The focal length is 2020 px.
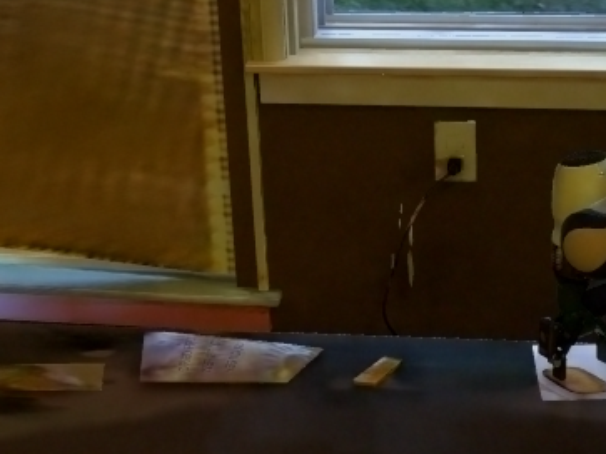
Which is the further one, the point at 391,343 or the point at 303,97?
the point at 303,97

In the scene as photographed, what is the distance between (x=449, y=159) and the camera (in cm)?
365.8

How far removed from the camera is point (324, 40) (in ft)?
12.064

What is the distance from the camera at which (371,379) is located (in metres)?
3.061

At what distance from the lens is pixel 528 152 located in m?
3.644

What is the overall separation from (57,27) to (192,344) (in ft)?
2.786

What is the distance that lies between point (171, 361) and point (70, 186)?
840mm

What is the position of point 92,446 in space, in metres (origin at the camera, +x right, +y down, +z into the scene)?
(-0.308, 0.321, 2.935)

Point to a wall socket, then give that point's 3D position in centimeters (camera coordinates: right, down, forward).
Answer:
(448,139), at (26.1, -15.7, 365.2)

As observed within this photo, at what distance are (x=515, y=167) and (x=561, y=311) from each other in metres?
0.733

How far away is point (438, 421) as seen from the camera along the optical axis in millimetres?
2957

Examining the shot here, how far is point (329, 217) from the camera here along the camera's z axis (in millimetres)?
3770

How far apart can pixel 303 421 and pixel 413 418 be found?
0.532 ft

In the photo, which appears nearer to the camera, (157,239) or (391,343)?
(391,343)

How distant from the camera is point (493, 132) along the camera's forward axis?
363.9 centimetres

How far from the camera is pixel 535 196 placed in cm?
367.8

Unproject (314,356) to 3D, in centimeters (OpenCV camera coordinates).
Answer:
(1.8, 20.1, 313.7)
